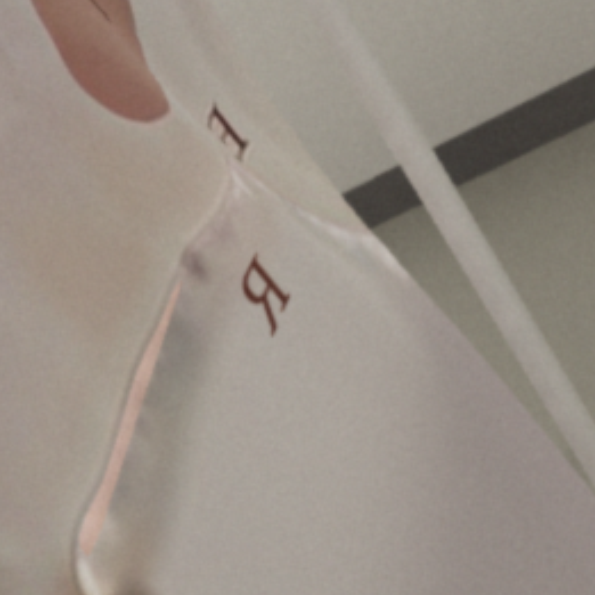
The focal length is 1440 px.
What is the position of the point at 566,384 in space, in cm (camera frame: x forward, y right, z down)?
(96.7, 17.6, 5.8)

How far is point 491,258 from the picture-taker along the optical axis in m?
0.924

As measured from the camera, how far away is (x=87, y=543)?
1.489ft

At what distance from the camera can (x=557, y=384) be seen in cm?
96.3

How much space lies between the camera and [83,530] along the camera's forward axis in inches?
17.94

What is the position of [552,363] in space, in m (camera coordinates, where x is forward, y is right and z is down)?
(0.959, 0.166, 0.044)

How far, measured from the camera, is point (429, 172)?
89.3cm

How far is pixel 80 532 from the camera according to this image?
1.493ft

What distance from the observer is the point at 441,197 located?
0.900m

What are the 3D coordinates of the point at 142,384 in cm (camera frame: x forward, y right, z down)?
(52.7, -5.7, 3.2)

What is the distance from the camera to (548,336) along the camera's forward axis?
220.2 centimetres

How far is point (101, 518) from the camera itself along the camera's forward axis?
1.516 ft

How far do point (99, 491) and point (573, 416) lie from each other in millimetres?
561
